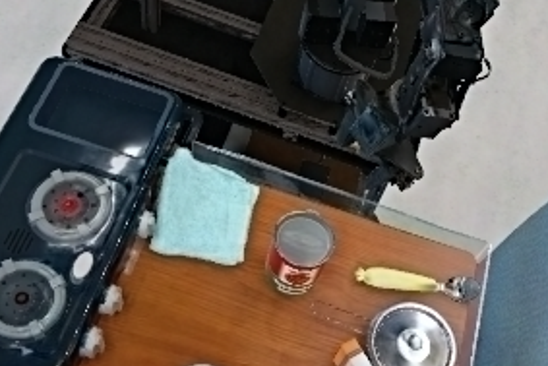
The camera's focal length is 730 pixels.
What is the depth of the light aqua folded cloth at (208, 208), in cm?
84.1
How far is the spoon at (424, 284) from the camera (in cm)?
85.8
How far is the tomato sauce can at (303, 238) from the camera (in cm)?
82.1
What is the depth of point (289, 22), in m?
0.981
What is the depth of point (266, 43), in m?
0.958
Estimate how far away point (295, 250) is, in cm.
76.6
